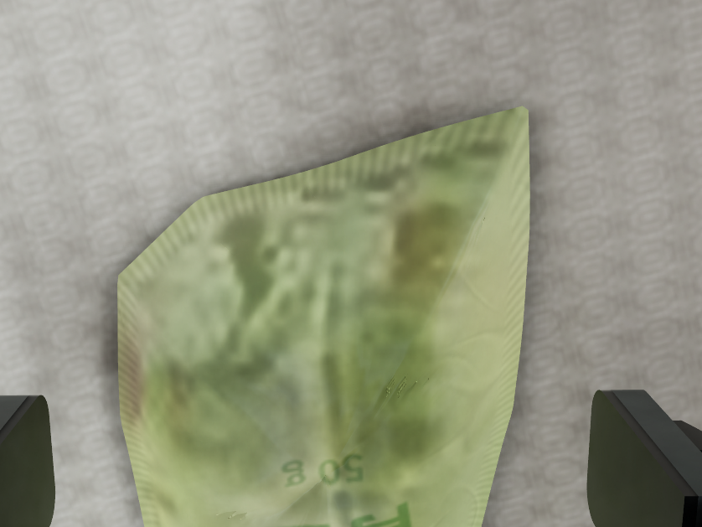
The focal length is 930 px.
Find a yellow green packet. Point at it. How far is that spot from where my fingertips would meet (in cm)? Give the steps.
Where the fingertips would meet: at (320, 433), depth: about 15.3 cm
Yellow green packet: at (233, 374), depth: about 15.7 cm
Forward = object depth - fingertip depth = 15.7 - 15.3 = 0.4 cm
Right of the fingertips: about -1.5 cm
Down from the fingertips: about -0.9 cm
Total distance = sqrt(forward^2 + right^2 + down^2) = sqrt(0.4^2 + (-1.5)^2 + (-0.9)^2) = 1.8 cm
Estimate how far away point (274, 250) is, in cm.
16.3
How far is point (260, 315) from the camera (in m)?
0.158
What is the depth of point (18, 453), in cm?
13.2
